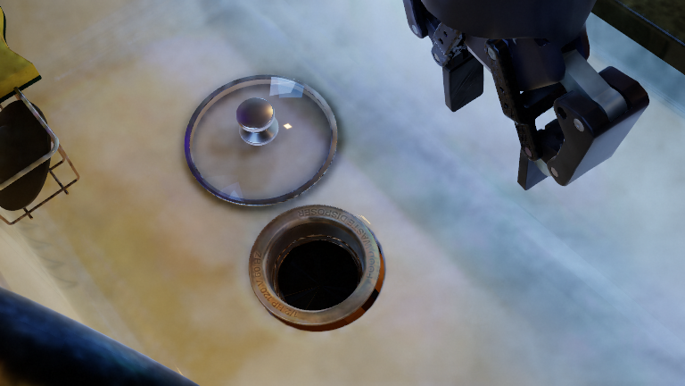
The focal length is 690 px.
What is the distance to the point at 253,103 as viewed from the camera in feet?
2.042

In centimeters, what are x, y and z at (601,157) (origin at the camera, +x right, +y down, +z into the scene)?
(11.2, -1.5, 29.7)

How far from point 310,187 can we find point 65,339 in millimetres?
563

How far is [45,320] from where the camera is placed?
0.066 meters

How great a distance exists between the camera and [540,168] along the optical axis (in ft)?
1.092

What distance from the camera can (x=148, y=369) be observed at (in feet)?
0.232

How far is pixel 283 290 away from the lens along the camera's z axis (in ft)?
2.101

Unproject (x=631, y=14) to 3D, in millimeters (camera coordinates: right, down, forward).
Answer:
(181, -111, 428)

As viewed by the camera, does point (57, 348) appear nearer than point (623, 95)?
Yes

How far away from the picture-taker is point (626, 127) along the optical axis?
273 millimetres

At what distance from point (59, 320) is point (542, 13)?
213 millimetres

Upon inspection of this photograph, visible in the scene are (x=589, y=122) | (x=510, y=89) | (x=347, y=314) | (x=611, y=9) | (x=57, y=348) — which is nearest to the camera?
(x=57, y=348)

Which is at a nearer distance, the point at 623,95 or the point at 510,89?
the point at 623,95

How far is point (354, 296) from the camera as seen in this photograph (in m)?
0.582

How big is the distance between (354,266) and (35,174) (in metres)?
0.288

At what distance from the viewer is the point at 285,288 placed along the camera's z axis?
2.104 ft

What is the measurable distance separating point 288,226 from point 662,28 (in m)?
0.342
